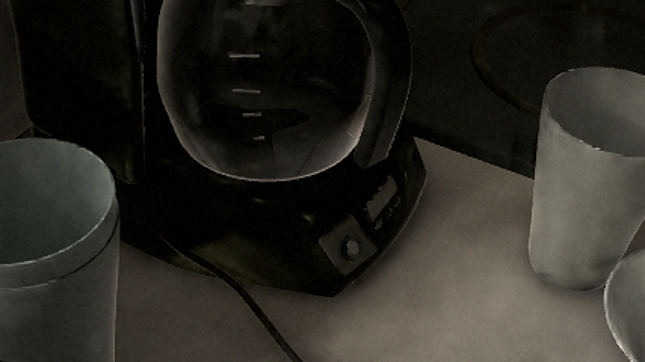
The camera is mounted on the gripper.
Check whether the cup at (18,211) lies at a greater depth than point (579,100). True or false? false
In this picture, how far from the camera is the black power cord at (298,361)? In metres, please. I'd say 0.526 metres.
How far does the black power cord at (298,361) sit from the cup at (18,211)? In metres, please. roughly 0.175 metres
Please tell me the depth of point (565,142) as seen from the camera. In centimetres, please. Its depth is about 52.1 centimetres.
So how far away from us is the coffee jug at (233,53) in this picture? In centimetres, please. Its depth is about 50.9 centimetres.
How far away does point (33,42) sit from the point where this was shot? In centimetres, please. I'd say 55.2 centimetres.
